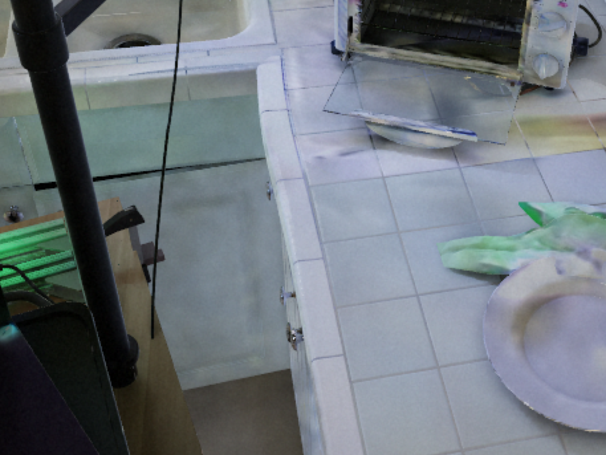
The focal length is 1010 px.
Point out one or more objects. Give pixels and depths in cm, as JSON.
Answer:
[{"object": "white plate", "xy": [582, 357], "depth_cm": 119.8}, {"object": "toaster oven", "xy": [431, 12], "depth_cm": 160.1}, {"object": "green cloth", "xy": [582, 234], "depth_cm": 129.5}]

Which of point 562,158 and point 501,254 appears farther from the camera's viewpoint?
point 562,158

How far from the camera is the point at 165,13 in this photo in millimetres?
2091

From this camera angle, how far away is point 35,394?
3.635ft

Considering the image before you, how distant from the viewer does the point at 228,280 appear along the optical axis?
1.989 metres

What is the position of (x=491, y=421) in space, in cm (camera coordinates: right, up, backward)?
(21.3, -21.7, -115.0)

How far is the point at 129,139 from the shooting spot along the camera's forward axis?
5.642 feet

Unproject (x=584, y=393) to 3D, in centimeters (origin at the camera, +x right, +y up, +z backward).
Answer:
(32.4, -19.1, -116.4)

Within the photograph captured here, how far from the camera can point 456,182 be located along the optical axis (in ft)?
4.667

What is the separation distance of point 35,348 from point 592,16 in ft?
3.315

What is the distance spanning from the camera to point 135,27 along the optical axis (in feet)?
6.789

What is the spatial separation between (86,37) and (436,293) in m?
1.074

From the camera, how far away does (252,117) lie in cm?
171.8

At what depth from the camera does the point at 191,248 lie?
6.259 feet

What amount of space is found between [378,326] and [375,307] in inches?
1.23

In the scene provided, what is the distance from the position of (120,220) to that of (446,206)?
47.9 cm
